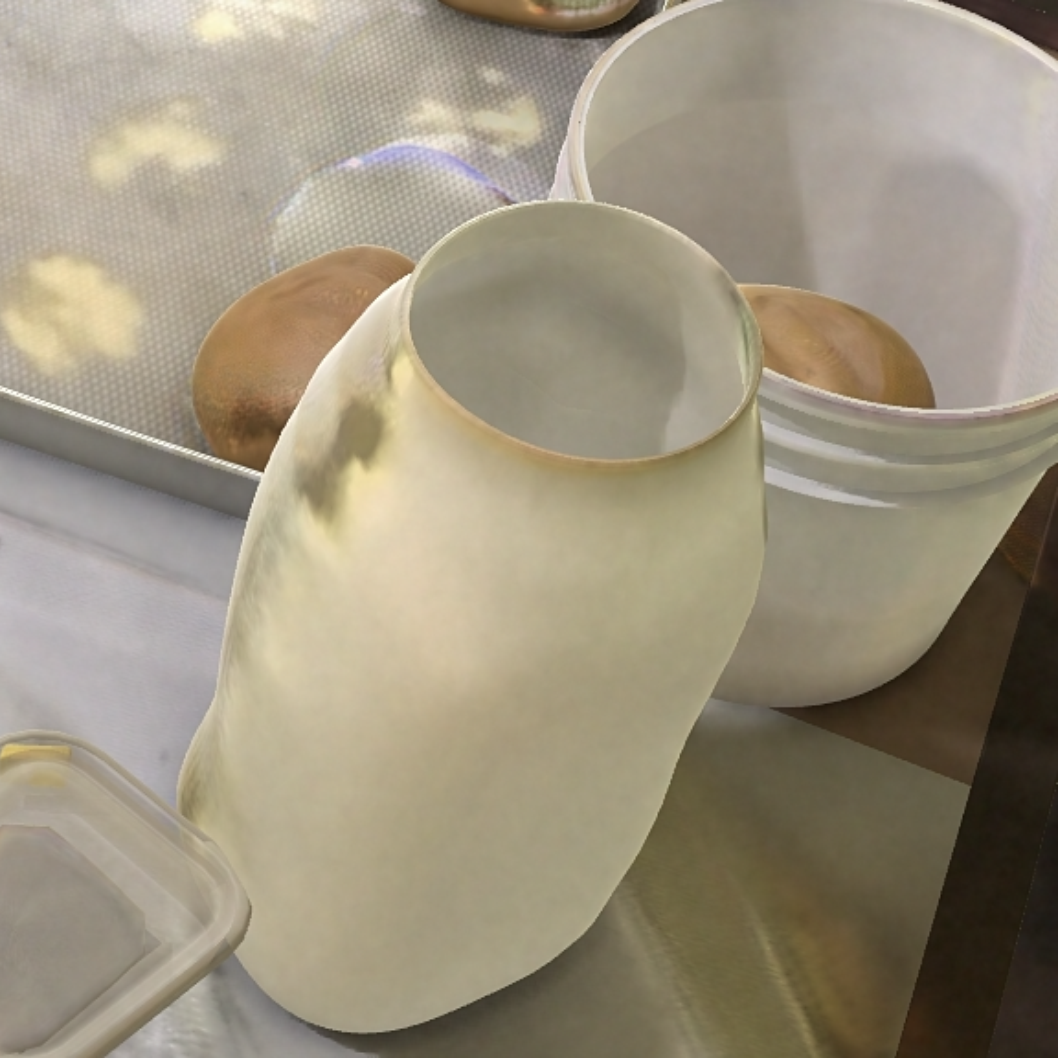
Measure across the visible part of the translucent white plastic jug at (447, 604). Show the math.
True size ≈ 14.7 cm
Edges: (250, 513), (695, 719)
Size in the image = sqrt((695 - 250)^2 + (719 - 513)^2) = 490 px
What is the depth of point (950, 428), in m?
0.93
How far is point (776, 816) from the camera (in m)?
1.04
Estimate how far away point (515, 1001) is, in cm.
97.8
